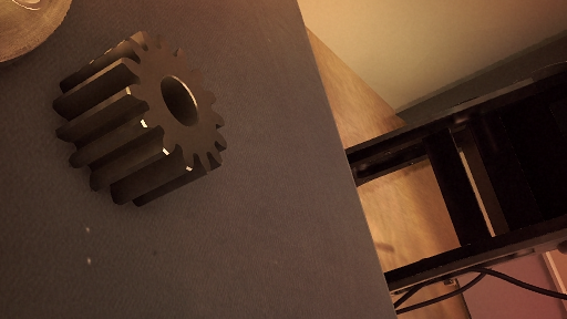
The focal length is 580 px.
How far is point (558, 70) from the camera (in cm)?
59.8
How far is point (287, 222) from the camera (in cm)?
24.5
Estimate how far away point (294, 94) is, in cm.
31.9
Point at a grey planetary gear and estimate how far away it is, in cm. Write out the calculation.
Pixel: (150, 131)
Edges: (99, 56), (177, 189)
Size in the image = √((177 - 99)² + (189 - 56)²) = 154 px
True size ≈ 4.0 cm
Distance from the camera = focal length · true size / size in the image = 580 · 4.0 / 154 = 15.1 cm
